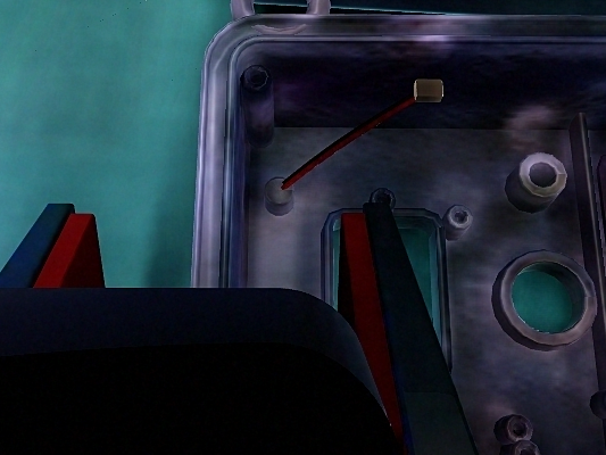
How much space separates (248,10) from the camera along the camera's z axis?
0.449 feet

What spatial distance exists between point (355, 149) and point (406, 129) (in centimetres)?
1.2

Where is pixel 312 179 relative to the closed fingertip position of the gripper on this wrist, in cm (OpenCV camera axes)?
(1.3, -1.8, 5.1)

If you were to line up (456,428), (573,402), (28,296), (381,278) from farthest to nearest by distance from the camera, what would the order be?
(573,402)
(381,278)
(456,428)
(28,296)

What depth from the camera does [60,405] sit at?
2.7 cm

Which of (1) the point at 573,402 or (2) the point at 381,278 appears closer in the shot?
(2) the point at 381,278

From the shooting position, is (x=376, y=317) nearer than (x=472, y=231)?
Yes

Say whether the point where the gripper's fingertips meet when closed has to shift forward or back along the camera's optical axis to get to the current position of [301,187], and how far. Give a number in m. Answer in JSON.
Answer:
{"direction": "forward", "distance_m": 0.050}

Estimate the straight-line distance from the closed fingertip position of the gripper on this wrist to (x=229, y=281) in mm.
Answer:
13

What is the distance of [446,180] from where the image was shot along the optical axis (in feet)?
0.523

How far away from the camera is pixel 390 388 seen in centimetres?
7.2

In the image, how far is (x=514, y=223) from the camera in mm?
157

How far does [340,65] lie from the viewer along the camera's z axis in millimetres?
140

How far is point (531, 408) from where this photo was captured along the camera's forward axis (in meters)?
0.145

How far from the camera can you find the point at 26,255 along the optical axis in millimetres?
90

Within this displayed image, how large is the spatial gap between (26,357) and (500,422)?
5.00 inches

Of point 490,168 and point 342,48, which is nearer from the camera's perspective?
point 342,48

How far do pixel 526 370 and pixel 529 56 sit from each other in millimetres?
59

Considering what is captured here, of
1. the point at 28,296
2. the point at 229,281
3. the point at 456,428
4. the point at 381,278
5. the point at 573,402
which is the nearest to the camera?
the point at 28,296

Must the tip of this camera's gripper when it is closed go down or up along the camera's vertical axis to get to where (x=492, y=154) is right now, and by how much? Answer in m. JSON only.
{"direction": "up", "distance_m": 0.023}

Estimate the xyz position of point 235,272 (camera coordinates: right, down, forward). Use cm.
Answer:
(-1.2, 0.8, 13.5)

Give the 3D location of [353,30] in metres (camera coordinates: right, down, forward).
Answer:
(0.009, -0.035, 0.136)

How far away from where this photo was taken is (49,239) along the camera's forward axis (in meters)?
0.094

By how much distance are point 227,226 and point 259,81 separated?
33 millimetres

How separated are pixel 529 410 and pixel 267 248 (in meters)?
0.059

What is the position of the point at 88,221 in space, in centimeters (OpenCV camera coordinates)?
(-2.8, -0.1, 9.9)

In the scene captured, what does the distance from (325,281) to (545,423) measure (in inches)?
1.92
